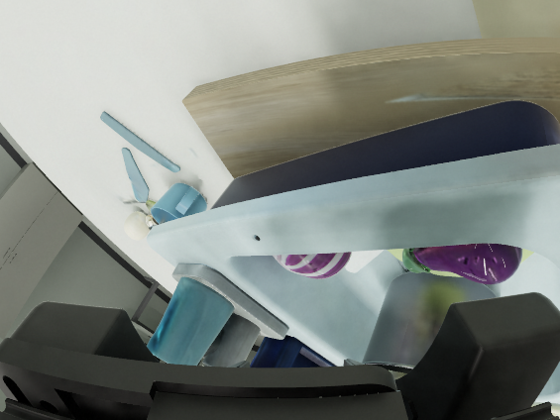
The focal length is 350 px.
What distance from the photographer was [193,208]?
366 millimetres

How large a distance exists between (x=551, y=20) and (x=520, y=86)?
37 millimetres

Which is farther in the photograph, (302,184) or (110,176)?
(110,176)

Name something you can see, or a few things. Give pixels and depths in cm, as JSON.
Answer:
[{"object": "blue toy knife", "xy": [174, 167], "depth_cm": 35.2}, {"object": "teal cup", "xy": [189, 303], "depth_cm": 20.8}, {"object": "blue utensil", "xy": [143, 195], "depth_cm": 45.3}, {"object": "cream rounded toy", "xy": [136, 227], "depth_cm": 49.5}]

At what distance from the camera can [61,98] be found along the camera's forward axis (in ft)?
1.169

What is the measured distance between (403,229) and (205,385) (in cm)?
8.2

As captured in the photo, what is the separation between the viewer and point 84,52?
270 mm

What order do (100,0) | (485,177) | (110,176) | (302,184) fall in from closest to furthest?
(485,177) < (302,184) < (100,0) < (110,176)

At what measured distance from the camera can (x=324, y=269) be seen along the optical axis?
18.5 centimetres

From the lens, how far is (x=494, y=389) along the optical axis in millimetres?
43

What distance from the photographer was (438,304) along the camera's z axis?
0.657ft

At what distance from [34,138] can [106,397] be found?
2.135 ft

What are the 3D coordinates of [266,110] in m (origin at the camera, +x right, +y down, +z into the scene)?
(-0.009, -0.062, 0.213)

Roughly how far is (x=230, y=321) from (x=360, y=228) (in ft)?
0.526

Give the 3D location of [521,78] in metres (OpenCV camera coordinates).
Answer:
(0.106, -0.059, 0.122)

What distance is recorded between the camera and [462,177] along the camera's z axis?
8.2 cm

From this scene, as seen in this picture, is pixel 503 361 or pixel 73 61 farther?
pixel 73 61

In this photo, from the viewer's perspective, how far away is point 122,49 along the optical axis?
0.247 meters
